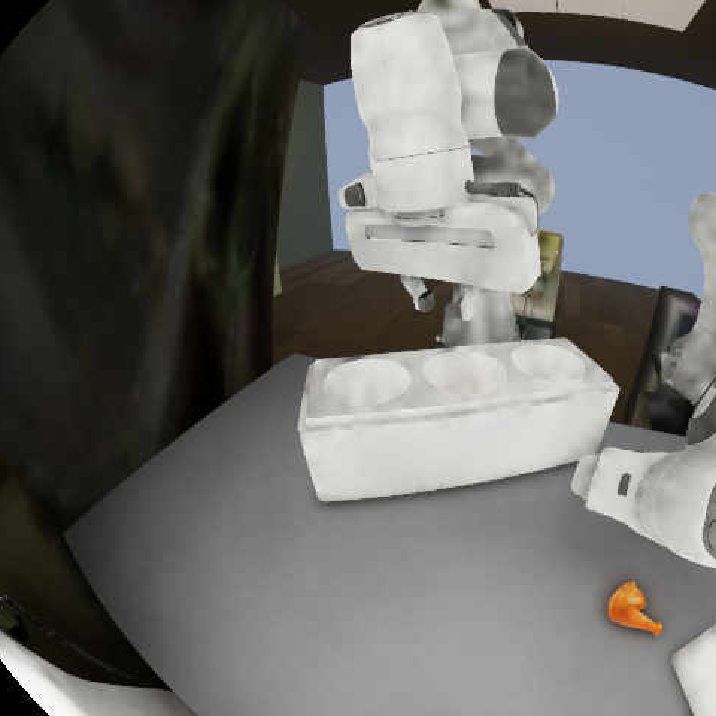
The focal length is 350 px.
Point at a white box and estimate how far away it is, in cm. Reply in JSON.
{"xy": [394, 452], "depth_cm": 37.0}
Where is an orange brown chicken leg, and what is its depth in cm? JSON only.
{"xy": [627, 613], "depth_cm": 21.6}
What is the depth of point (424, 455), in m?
0.378
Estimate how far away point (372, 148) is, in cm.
25.0
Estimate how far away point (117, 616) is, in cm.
21.3
